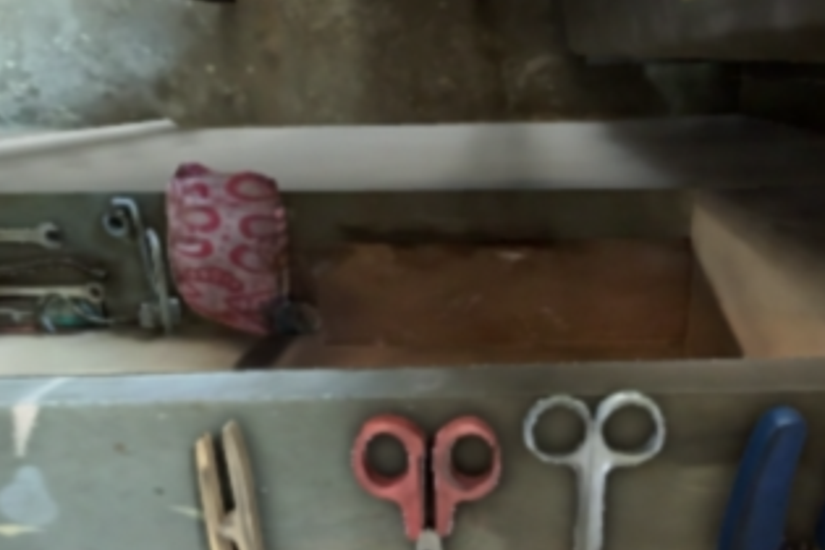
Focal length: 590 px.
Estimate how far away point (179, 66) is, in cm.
151.4
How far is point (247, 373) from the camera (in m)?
0.280
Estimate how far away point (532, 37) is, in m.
1.477
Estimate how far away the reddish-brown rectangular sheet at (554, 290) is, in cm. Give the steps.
Actual size: about 43.9 cm
Edges: (317, 294), (691, 289)
Size in the image = sqrt((691 - 317)^2 + (294 - 289)^2) = 374 px
Depth = focal length * actual size / size in the image = 590 * 43.9 / 374 = 69.3 cm
